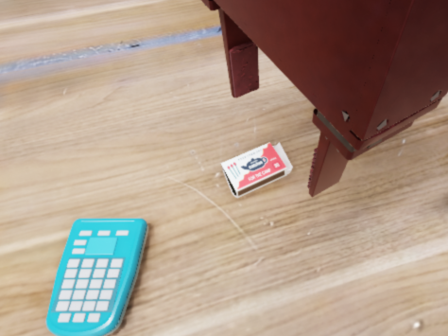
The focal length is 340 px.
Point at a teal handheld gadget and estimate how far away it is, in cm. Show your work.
Location: (80, 277)
Edge pixels: (58, 267), (133, 285)
Size in pixels = sqrt((133 - 58)**2 + (285 - 267)**2) = 77 px
Real size ~ 6.0 cm
Distance = focal length * real size / size in pixels = 340 * 6.0 / 77 = 26.5 cm
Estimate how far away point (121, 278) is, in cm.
25.9
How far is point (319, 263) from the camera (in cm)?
28.4
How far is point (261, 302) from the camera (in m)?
0.267
